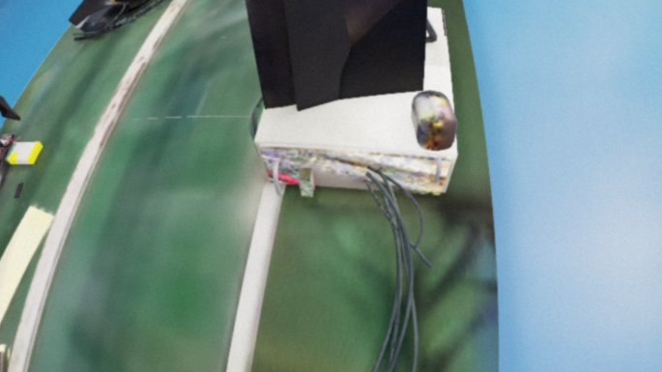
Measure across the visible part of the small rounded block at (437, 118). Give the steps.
Real size ≈ 6.7 cm
Edge pixels: (412, 125), (455, 115)
Apparent size = sqrt((455 - 412)^2 + (125 - 115)^2) = 44 px
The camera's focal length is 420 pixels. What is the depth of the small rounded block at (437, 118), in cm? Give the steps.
Depth = focal length * real size / apparent size = 420 * 6.7 / 44 = 64.0 cm
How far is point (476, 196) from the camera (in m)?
0.717
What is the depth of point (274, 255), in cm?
68.0
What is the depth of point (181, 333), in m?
0.635
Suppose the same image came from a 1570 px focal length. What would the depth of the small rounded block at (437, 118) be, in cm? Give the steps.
Depth = focal length * real size / apparent size = 1570 * 6.7 / 44 = 239.1 cm
